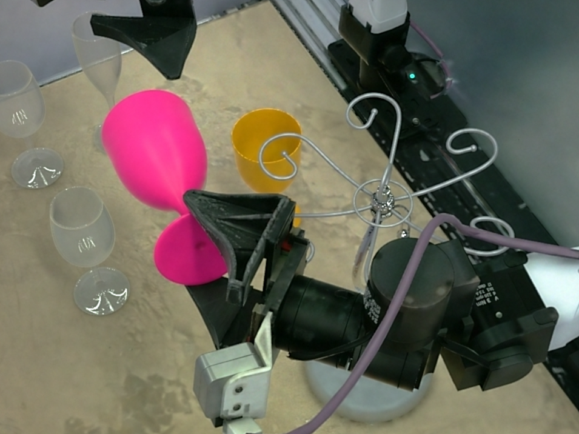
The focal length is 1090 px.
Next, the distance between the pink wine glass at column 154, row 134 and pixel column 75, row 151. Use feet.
2.0
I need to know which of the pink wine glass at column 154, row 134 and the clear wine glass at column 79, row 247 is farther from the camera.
clear wine glass
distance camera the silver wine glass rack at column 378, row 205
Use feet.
3.3
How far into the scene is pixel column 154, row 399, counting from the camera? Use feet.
4.2
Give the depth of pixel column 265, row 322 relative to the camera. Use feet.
2.5
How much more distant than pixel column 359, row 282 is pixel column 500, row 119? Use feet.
1.4
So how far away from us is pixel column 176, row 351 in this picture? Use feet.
4.3
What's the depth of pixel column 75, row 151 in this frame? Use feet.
4.9
